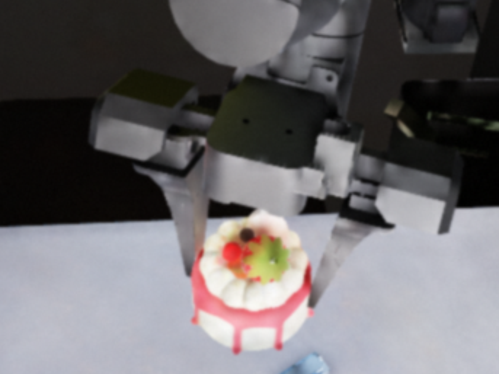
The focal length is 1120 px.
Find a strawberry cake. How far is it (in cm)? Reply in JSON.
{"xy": [232, 296], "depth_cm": 57.4}
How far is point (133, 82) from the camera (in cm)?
57.3
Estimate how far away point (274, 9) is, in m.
0.443
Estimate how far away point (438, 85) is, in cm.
118.4
